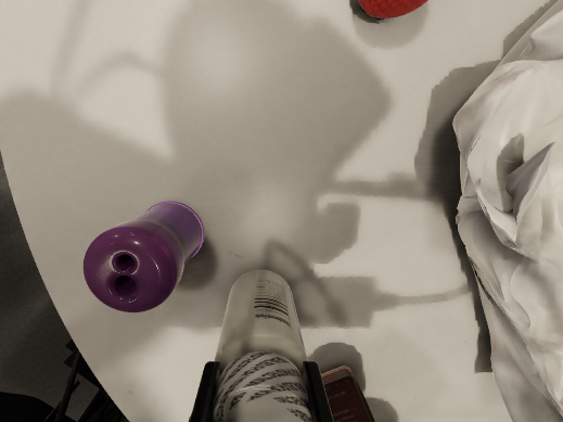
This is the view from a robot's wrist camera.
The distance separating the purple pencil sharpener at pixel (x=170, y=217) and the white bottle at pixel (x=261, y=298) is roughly 7 centimetres.
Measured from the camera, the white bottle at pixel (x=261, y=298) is 13 centimetres away.
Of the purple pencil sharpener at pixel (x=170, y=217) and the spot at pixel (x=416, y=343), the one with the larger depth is the spot at pixel (x=416, y=343).
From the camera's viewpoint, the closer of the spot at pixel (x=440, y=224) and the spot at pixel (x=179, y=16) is the spot at pixel (x=179, y=16).
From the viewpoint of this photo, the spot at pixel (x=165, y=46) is 12 centimetres away.
